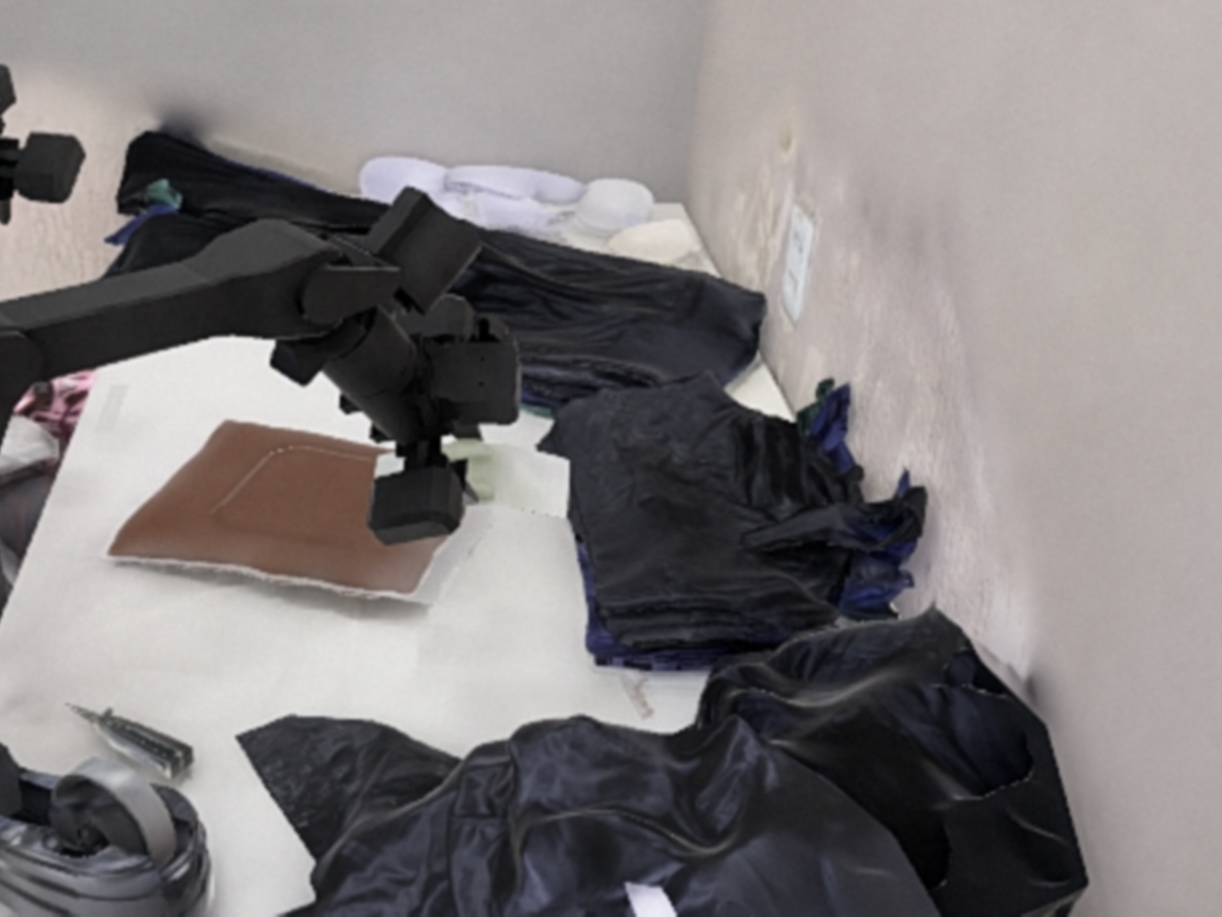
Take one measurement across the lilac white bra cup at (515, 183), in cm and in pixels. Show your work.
Actual size ≈ 19.5 cm
Endpoints: (444, 174), (581, 192)
Size in pixels = √((581 − 444)² + (192 − 174)²) = 138 px
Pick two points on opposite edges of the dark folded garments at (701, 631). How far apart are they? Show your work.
Actual size ≈ 14.8 cm
Endpoints: (601, 623), (785, 638)
Size in pixels = √((785 − 601)² + (638 − 623)²) = 185 px
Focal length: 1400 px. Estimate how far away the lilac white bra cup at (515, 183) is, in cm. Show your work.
Depth = focal length × actual size ÷ size in pixels = 1400 × 19.5 ÷ 138 = 197.8 cm
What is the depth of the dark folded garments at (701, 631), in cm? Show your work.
Depth = focal length × actual size ÷ size in pixels = 1400 × 14.8 ÷ 185 = 112.0 cm
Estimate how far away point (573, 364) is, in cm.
148.3
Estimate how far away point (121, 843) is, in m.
0.845
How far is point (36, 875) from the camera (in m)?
0.847
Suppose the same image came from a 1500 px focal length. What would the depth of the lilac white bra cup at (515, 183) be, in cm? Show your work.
Depth = focal length × actual size ÷ size in pixels = 1500 × 19.5 ÷ 138 = 212.0 cm
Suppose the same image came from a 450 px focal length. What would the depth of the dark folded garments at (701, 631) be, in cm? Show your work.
Depth = focal length × actual size ÷ size in pixels = 450 × 14.8 ÷ 185 = 36.0 cm
